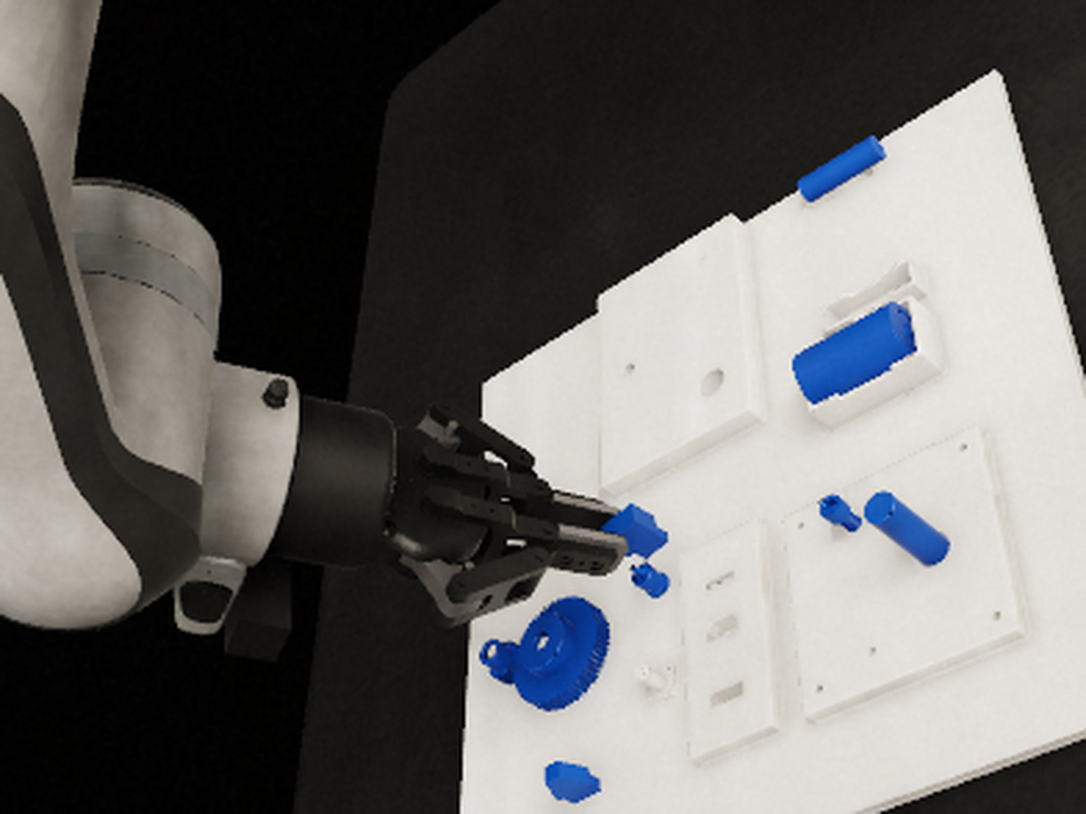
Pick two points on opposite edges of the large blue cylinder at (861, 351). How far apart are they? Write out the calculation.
True span ≈ 6.3 cm
Edges: (798, 386), (911, 324)
Span in the image = √((911 − 798)² + (386 − 324)²) = 129 px
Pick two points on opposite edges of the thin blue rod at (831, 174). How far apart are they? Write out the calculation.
True span ≈ 5.2 cm
Edges: (800, 194), (880, 145)
Span in the image = √((880 − 800)² + (194 − 145)²) = 94 px
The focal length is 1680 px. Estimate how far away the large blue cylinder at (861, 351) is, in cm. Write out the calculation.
Distance from the camera = focal length × true span / span in the image = 1680 × 6.3 / 129 = 82.0 cm
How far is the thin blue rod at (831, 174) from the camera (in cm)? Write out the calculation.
Distance from the camera = focal length × true span / span in the image = 1680 × 5.2 / 94 = 92.9 cm
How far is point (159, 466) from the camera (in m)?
0.598
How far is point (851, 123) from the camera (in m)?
0.979
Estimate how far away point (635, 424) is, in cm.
94.2
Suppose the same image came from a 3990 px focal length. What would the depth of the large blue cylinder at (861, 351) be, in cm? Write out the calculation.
Distance from the camera = focal length × true span / span in the image = 3990 × 6.3 / 129 = 194.9 cm
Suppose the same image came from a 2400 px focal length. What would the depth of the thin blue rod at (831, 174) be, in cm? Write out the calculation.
Distance from the camera = focal length × true span / span in the image = 2400 × 5.2 / 94 = 132.8 cm
